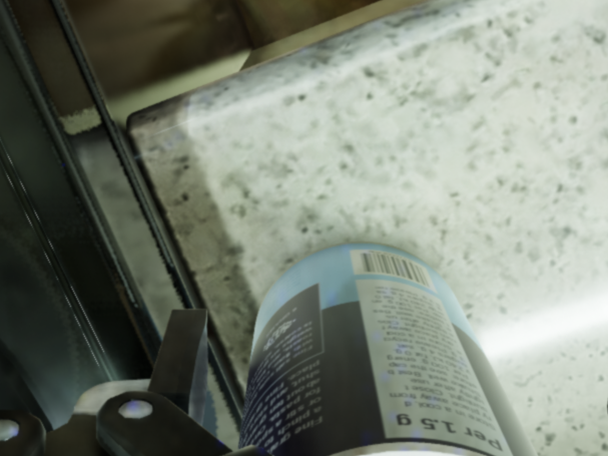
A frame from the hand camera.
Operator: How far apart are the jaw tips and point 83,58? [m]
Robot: 0.144 m.
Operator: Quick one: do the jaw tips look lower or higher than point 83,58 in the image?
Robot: Lower.
